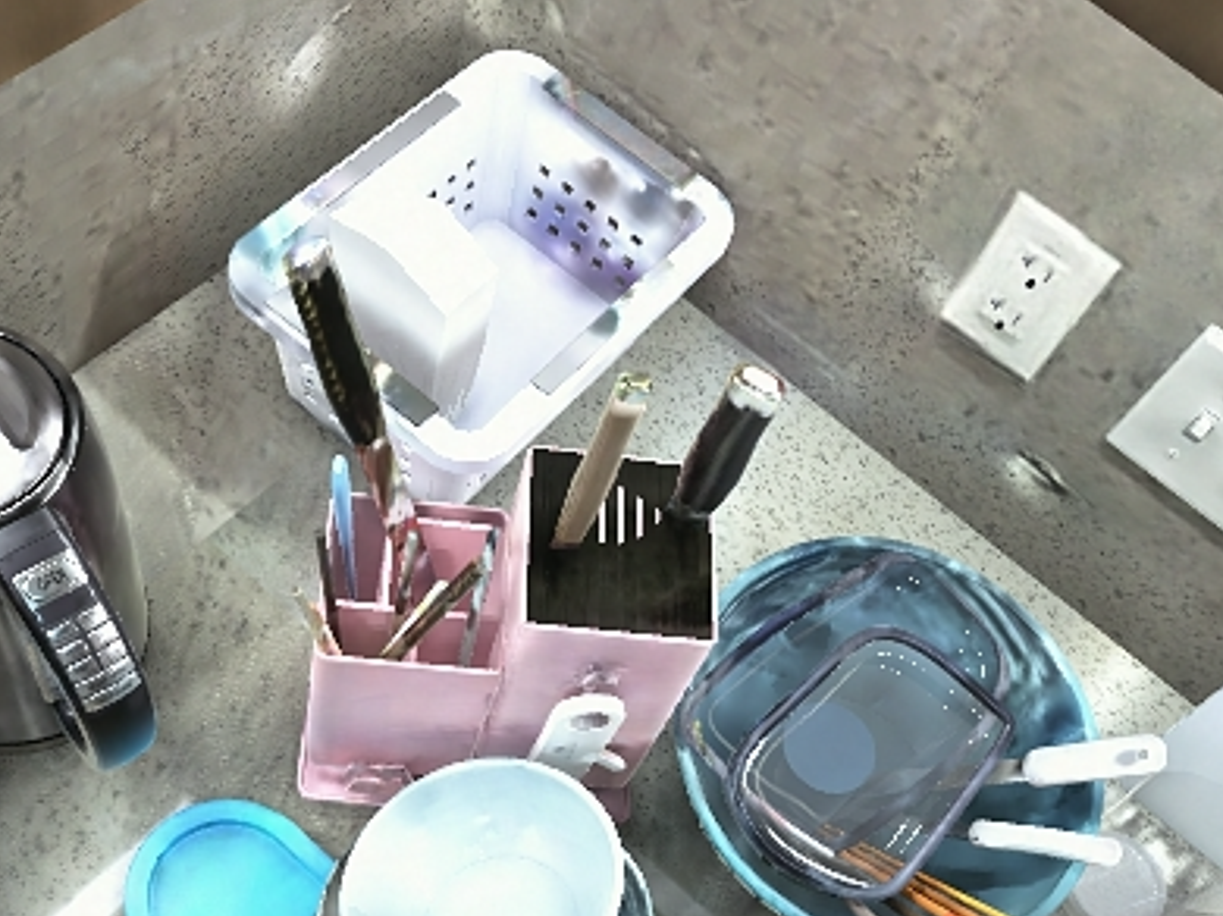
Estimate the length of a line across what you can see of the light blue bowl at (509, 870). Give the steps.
Real span ≈ 15.1 cm
Edges: (339, 890), (623, 890)
Span in pixels = 623 - 339 = 284 px
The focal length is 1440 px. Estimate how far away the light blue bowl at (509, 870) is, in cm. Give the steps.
Distance from the camera = focal length * real span / span in pixels = 1440 * 15.1 / 284 = 76.6 cm
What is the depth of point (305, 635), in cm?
92.0
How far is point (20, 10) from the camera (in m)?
0.313
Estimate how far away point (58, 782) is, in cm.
85.1
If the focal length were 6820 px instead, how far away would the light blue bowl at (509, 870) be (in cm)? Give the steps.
Distance from the camera = focal length * real span / span in pixels = 6820 * 15.1 / 284 = 362.6 cm
